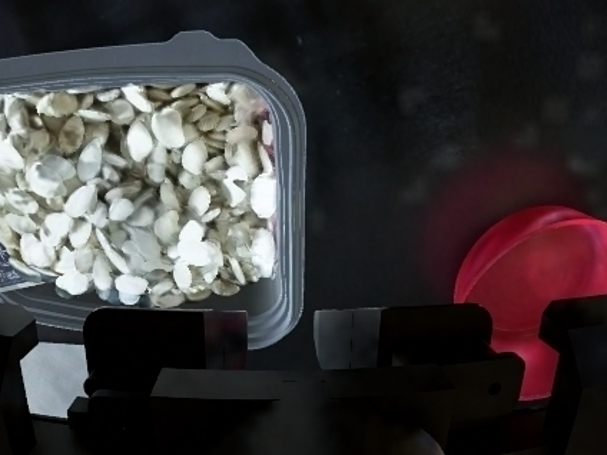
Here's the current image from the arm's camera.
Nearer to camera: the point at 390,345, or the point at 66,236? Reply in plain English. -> Of the point at 66,236 and the point at 390,345, the one nearer the lens is the point at 390,345.
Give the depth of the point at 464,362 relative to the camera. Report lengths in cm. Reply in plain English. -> The camera sees the point at 464,362 at a depth of 9.1 centimetres.
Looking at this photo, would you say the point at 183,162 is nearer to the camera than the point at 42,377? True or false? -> true
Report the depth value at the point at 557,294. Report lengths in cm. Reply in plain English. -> The camera sees the point at 557,294 at a depth of 27.8 centimetres.
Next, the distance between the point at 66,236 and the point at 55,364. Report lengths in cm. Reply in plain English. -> The distance of the point at 66,236 from the point at 55,364 is about 17.3 centimetres.
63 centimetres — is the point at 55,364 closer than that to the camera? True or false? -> true
